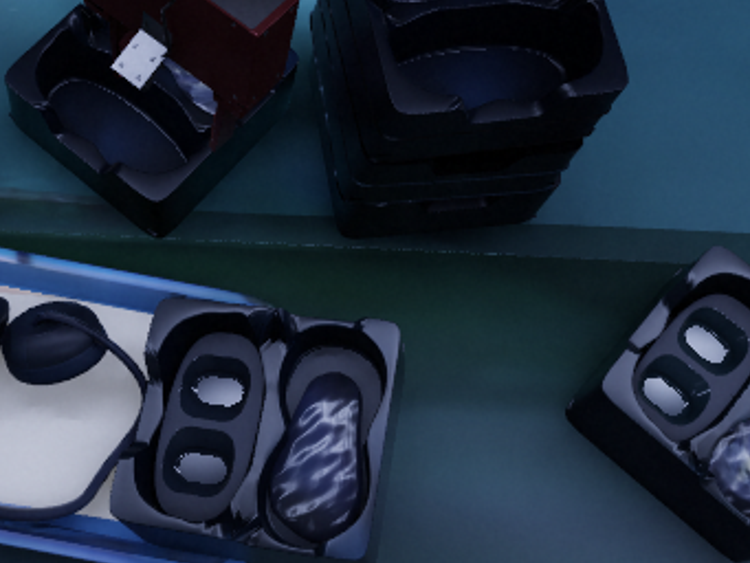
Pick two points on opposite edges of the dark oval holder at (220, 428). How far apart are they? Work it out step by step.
Actual size: about 8.3 cm
Edge pixels: (163, 417), (256, 436)
Size in the image = sqrt((256 - 163)^2 + (436 - 417)^2) = 95 px
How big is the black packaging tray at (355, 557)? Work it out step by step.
Actual size: about 20.7 cm
Edge pixels: (238, 560), (280, 307)
Size in the image = sqrt((280 - 238)^2 + (560 - 307)^2) = 256 px
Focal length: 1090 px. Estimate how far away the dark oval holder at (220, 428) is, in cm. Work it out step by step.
Distance = focal length * actual size / size in the image = 1090 * 8.3 / 95 = 95.2 cm
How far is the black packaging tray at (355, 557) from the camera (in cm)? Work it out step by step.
Distance = focal length * actual size / size in the image = 1090 * 20.7 / 256 = 88.1 cm
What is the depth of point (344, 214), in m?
1.03
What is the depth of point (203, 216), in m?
1.05
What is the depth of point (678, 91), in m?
1.14
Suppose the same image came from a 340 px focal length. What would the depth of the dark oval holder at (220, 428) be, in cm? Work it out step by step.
Distance = focal length * actual size / size in the image = 340 * 8.3 / 95 = 29.7 cm
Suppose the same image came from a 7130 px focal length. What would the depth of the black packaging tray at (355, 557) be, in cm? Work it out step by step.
Distance = focal length * actual size / size in the image = 7130 * 20.7 / 256 = 576.5 cm
